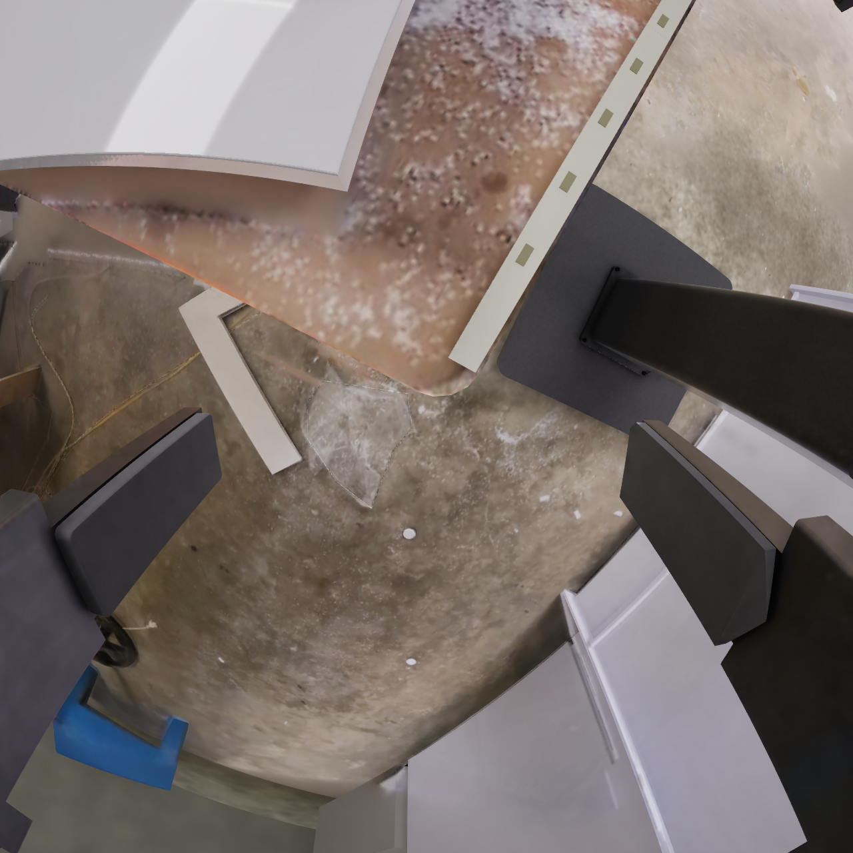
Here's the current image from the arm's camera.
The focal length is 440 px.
The end effector points straight at the off-white trim strip at (612, 103) after shifting 7.8 cm to the right and 11.1 cm up.
Relative to the jaws and in their own frame, pixel (234, 139) is 4.4 cm to the left, 6.7 cm up and 2.6 cm forward.
The vertical component of pixel (174, 143)'s offset from the gripper axis, in the wrist image, is 7.0 cm up.
